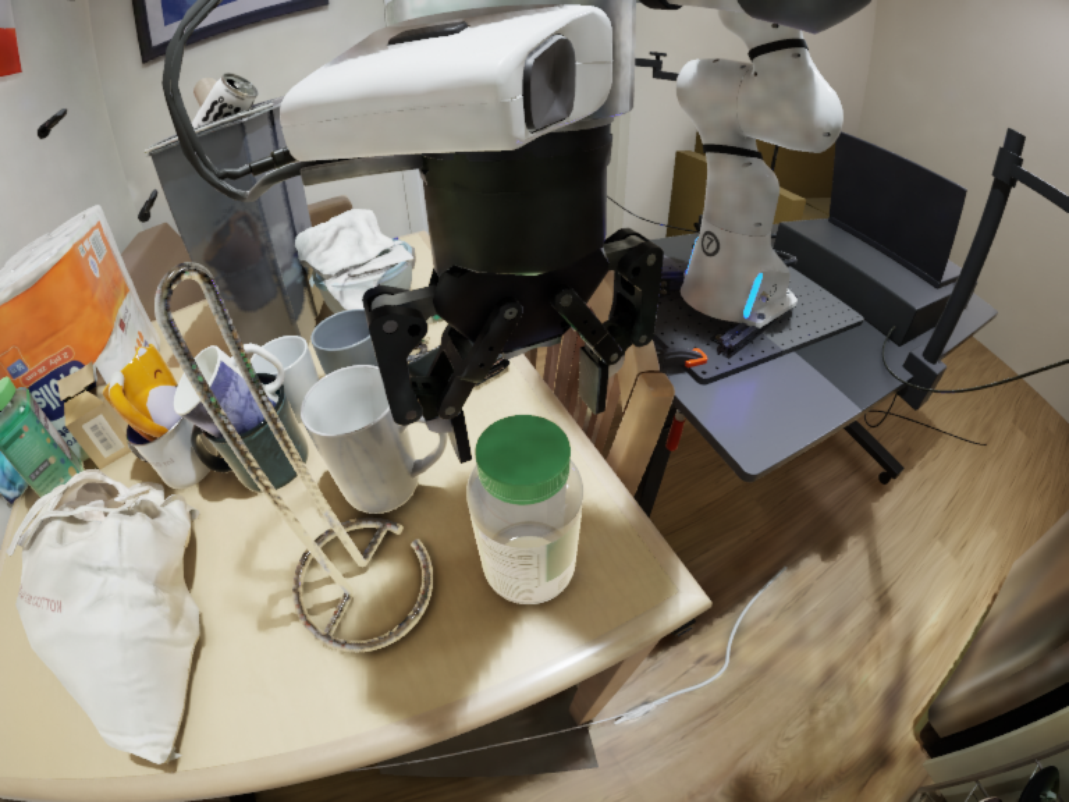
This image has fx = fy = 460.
Would the green lid @ (515, 442) go between two walls 0.1 metres apart?
=> Yes.
Estimate how far from the lens the large white mug @ (341, 421) is. No need to be exact.
=> 0.43 metres.
